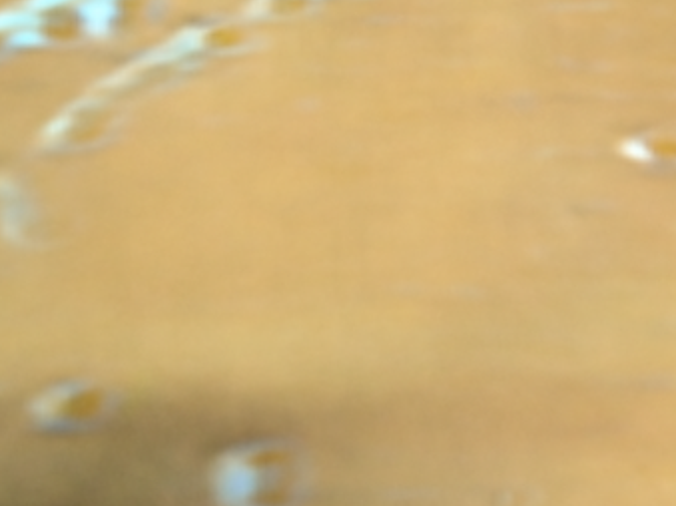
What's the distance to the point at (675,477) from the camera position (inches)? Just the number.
6.3
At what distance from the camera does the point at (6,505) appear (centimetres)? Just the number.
16.1
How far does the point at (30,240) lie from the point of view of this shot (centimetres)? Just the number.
17.1
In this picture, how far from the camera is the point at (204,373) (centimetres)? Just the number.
16.6
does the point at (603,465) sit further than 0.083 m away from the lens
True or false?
True
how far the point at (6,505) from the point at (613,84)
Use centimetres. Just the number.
5.9
